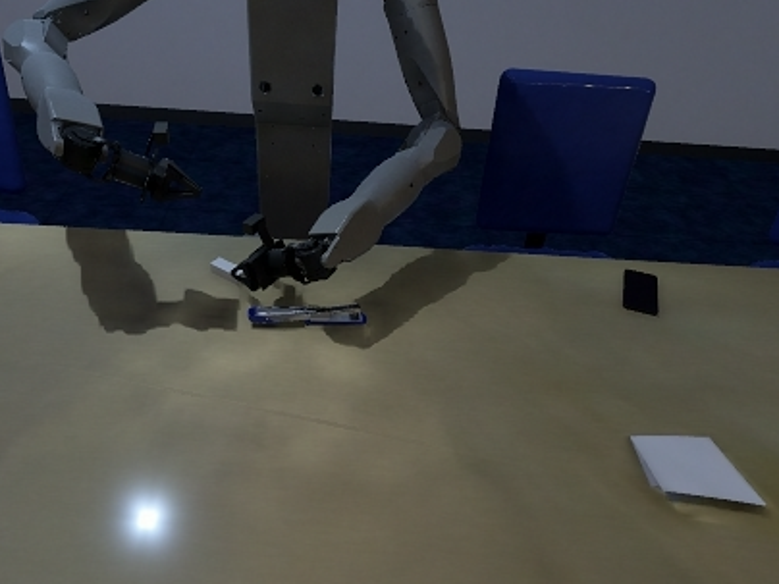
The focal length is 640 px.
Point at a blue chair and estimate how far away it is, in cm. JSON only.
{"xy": [554, 153], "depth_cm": 188.5}
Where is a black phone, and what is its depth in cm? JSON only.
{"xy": [639, 284], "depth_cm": 147.3}
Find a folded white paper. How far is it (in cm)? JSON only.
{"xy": [722, 478], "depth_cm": 106.2}
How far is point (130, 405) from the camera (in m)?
1.106
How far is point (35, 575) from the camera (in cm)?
87.1
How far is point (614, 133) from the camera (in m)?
1.858
